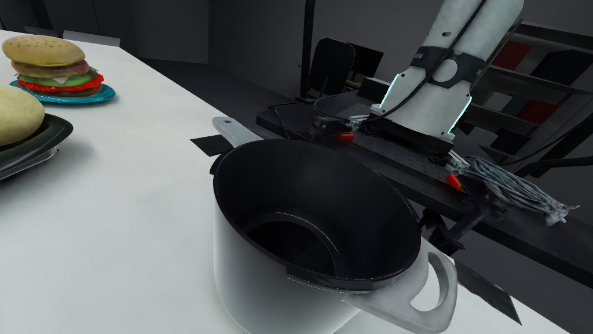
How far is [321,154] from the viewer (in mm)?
160

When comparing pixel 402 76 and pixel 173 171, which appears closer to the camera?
pixel 173 171

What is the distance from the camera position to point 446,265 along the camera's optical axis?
0.084 metres

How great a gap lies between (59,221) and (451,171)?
51.7cm

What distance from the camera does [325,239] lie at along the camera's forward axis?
0.175m

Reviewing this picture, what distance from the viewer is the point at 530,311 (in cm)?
17.4

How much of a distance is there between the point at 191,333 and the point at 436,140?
1.485 feet

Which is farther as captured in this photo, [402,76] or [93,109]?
[402,76]

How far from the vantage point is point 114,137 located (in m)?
0.221

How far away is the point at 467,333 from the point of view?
143 mm

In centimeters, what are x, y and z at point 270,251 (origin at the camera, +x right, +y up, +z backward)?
(-2.1, -6.9, -15.2)

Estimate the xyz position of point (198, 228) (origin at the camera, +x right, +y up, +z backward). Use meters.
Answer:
(-0.082, -0.051, -0.154)

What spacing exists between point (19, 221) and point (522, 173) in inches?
30.69

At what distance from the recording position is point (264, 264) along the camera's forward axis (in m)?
0.063

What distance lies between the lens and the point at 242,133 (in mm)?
160

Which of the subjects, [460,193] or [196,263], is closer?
[196,263]

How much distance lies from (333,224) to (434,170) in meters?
0.283
